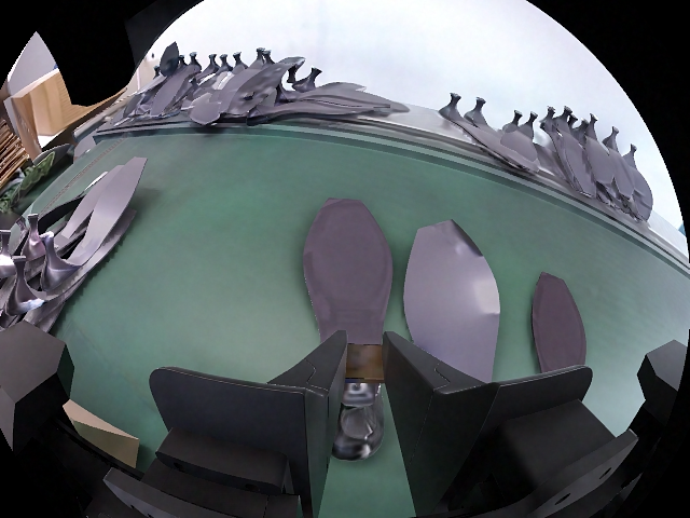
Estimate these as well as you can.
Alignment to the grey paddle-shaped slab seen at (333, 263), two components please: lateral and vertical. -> Needs 1.7 cm to the left and 0.6 cm up to point at the grey paddle-shaped slab seen at (333, 263).
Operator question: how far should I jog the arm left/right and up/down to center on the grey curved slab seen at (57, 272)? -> 33.2 cm to the left and 0.6 cm up.
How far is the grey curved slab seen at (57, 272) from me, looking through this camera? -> Its depth is about 17.1 cm.
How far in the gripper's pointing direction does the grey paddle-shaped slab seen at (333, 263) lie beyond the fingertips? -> 12.3 cm or so.
